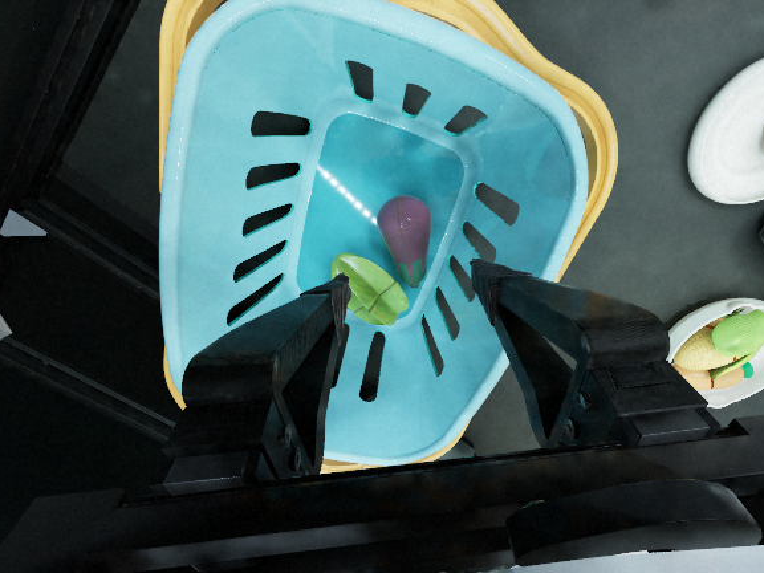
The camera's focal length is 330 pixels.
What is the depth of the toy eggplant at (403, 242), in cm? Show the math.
True size ~ 3.5 cm
Edges: (384, 242), (429, 242)
Size in pixels = 429 - 384 = 45 px
Depth = focal length * true size / size in pixels = 330 * 3.5 / 45 = 25.7 cm
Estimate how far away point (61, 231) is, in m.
0.265
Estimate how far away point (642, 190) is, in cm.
27.5
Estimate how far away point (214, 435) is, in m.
0.067
